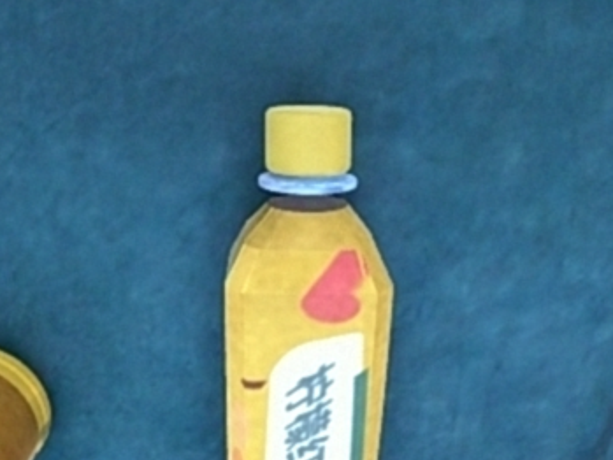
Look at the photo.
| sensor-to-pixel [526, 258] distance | 271 millimetres. |
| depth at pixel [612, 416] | 297 millimetres. |
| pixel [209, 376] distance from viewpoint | 276 millimetres. |
